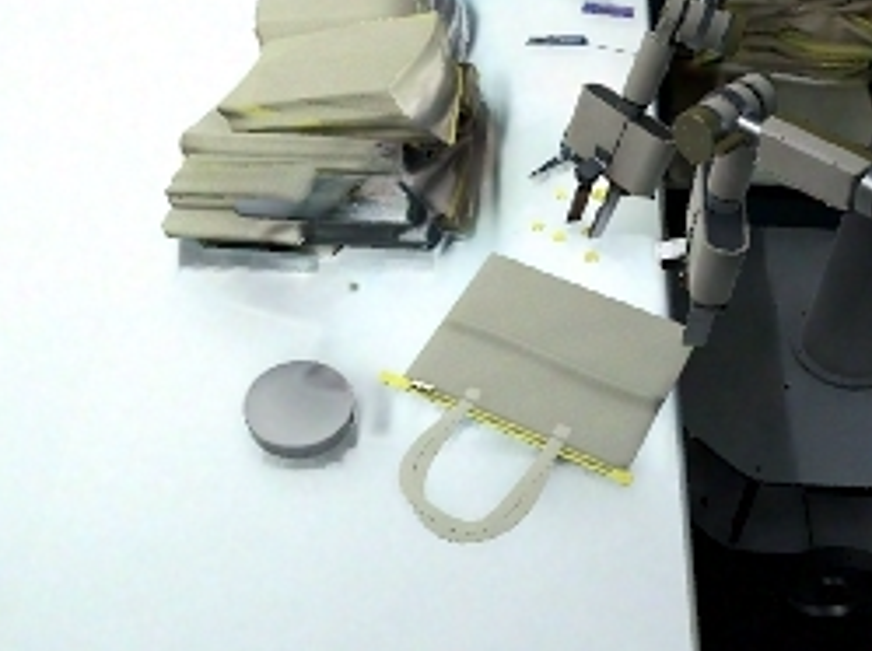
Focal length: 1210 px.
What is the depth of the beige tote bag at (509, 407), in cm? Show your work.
Real span ≈ 29.4 cm
Endpoints: (413, 363), (630, 463)
Apparent span = √((630 − 413)² + (463 − 363)²) = 239 px
Distance = focal length × real span / apparent span = 1210 × 29.4 / 239 = 148.8 cm
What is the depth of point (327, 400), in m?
1.427
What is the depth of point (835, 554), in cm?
199.8
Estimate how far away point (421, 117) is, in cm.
156.5
